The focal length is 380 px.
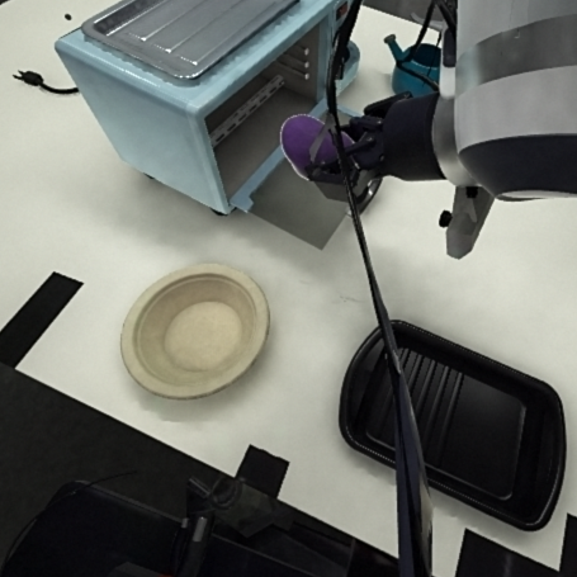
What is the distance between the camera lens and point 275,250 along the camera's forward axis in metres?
0.54

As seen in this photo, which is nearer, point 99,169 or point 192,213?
point 192,213

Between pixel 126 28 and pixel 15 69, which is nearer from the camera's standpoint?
pixel 126 28

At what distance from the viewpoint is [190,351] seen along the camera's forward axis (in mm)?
489

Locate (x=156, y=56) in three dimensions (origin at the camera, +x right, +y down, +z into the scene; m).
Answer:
(-0.133, -0.251, 0.419)

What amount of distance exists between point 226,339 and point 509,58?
41.8 cm

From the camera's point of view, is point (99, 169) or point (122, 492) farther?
point (122, 492)

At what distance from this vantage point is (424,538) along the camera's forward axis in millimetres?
149

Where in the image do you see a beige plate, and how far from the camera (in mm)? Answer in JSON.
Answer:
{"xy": [169, 331], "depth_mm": 501}

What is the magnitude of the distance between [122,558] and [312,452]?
21.2 centimetres

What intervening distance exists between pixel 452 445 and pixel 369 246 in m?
0.27

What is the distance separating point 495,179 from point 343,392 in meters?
0.31

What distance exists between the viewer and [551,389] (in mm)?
402

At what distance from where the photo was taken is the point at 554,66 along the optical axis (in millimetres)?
124

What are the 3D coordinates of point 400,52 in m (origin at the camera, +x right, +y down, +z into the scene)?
(0.208, -0.433, 0.628)

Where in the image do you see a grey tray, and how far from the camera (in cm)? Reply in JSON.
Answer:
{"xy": [208, 3], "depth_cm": 46.0}

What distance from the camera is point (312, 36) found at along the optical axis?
51.5 centimetres

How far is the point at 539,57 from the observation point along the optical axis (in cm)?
12.6

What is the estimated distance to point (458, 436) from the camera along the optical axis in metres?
0.42
